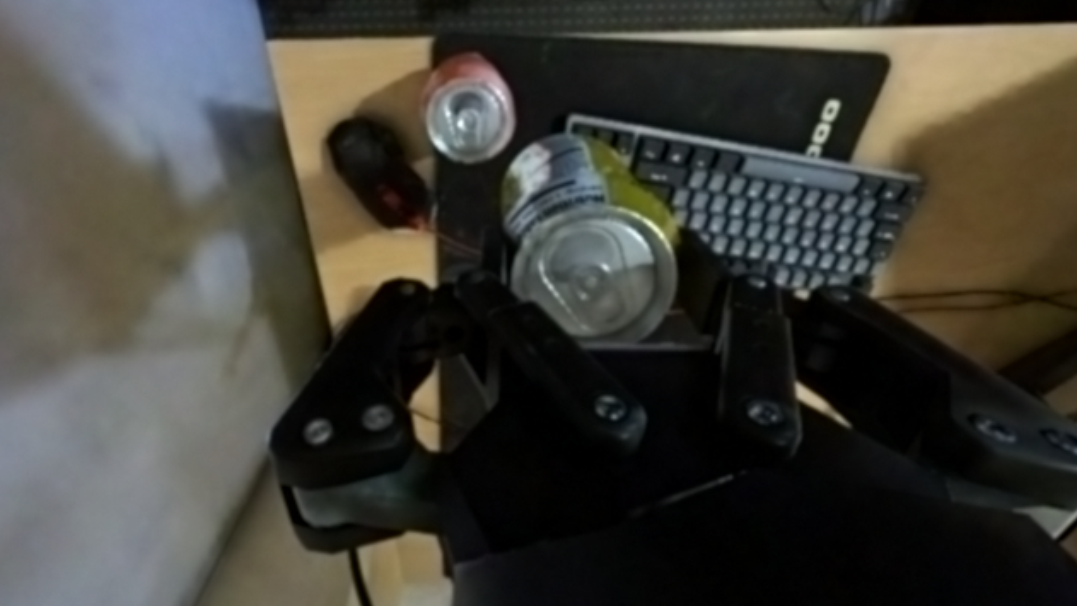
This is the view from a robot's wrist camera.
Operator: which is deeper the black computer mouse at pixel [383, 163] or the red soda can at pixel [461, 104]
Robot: the black computer mouse
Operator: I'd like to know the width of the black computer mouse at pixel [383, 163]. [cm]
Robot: 5.7 centimeters
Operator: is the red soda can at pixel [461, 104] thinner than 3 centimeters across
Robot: no
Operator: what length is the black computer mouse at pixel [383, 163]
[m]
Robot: 0.123 meters
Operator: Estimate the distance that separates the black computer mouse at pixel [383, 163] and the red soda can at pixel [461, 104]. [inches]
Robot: 4.9 inches
